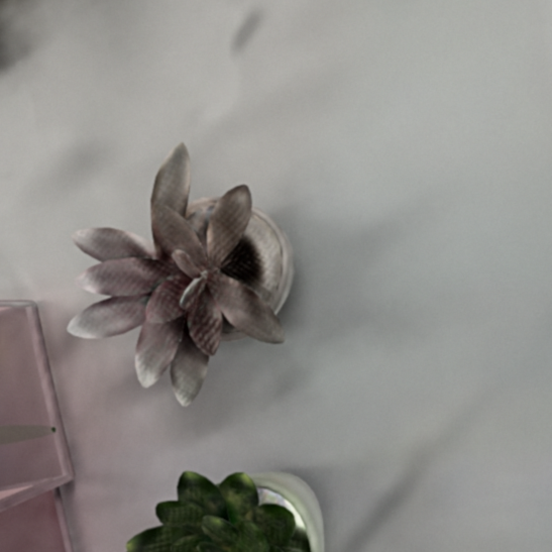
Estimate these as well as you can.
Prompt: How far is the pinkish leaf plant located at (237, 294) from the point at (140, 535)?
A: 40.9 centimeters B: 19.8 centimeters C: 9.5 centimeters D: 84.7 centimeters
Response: C

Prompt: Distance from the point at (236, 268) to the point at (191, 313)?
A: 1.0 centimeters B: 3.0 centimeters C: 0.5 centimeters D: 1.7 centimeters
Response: B

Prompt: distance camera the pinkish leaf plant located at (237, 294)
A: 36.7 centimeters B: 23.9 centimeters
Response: B

